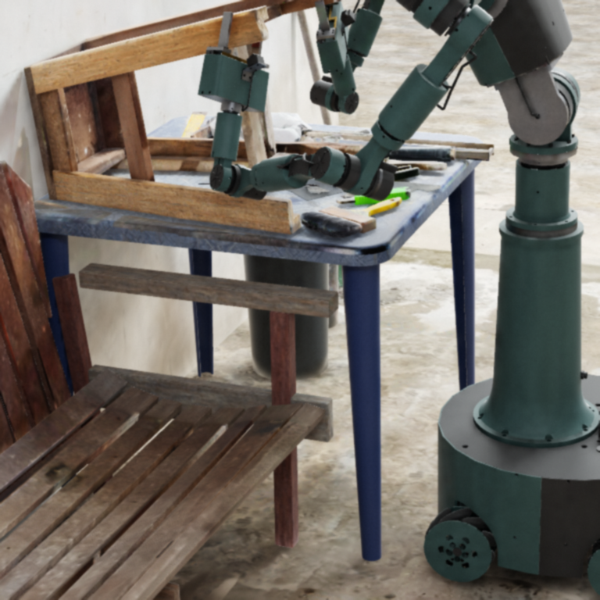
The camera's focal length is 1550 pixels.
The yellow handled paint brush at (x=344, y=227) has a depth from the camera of 2.9 m.
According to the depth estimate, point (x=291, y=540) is 3.2 m from the camera.
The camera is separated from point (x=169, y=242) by 3.0 m.
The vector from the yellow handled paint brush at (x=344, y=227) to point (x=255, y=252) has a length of 0.2 m.
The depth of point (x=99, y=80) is 3.3 m.
